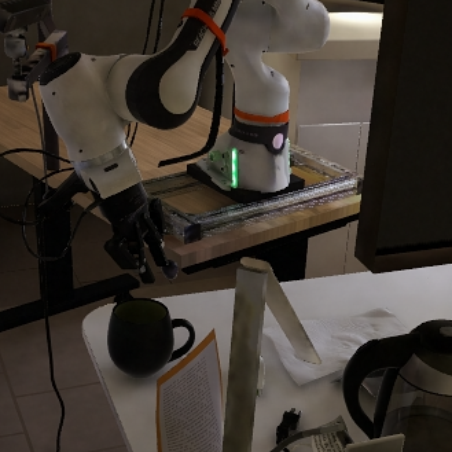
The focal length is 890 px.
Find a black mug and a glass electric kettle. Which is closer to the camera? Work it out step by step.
Black mug: at (146, 341), depth ~ 138.8 cm
Glass electric kettle: at (438, 377), depth ~ 117.7 cm
Comparison: 117.7 < 138.8
Closer to the camera: glass electric kettle
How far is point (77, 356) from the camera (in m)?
2.820
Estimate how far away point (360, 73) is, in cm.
290.0
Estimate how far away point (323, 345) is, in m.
1.576
